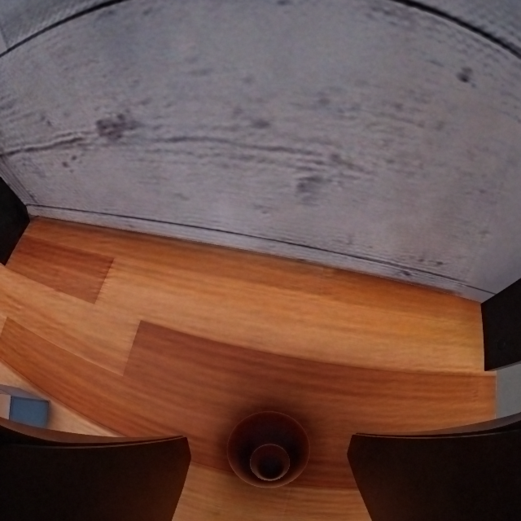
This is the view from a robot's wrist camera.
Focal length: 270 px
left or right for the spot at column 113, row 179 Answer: left
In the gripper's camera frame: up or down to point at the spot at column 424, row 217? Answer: up
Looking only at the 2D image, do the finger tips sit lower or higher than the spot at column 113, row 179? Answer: lower
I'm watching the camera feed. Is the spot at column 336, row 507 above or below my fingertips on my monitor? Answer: below
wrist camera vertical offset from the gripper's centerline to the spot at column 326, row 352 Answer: up 1.4 cm
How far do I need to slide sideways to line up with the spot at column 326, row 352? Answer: right 2.7 cm
